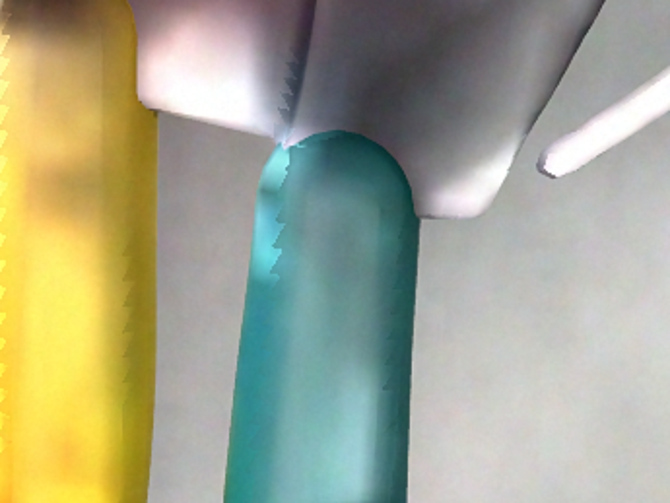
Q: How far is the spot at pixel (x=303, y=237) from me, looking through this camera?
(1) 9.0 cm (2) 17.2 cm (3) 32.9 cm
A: (1) 9.0 cm
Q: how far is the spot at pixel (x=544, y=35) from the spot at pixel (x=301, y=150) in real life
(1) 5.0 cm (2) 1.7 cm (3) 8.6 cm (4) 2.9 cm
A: (2) 1.7 cm
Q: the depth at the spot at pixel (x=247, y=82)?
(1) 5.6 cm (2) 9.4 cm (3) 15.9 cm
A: (2) 9.4 cm
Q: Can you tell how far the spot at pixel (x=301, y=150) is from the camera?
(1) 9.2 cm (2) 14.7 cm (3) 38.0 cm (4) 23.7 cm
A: (1) 9.2 cm
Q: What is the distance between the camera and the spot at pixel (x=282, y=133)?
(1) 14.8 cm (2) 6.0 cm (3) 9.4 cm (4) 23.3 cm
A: (3) 9.4 cm
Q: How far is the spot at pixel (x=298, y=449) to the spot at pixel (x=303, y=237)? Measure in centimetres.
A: 1.4 cm.
